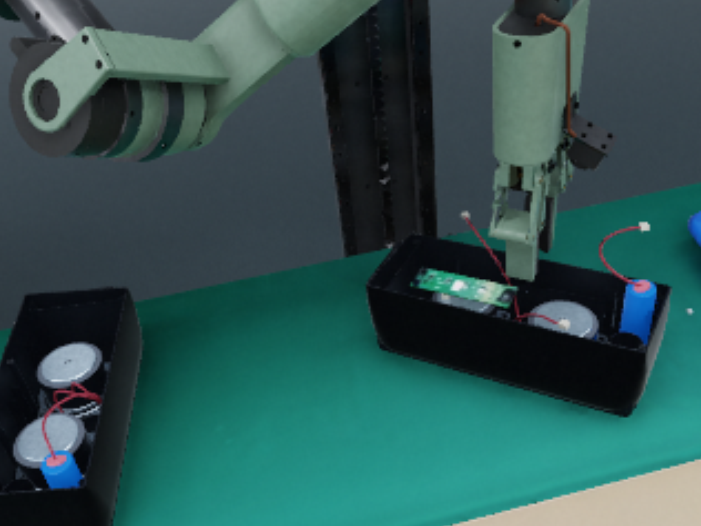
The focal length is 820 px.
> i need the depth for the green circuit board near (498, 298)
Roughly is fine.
66cm
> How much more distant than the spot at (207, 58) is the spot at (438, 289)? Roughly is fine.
13cm
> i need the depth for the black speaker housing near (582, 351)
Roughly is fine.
59cm
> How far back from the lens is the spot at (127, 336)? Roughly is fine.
67cm
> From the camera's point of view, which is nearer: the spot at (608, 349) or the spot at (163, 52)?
the spot at (163, 52)
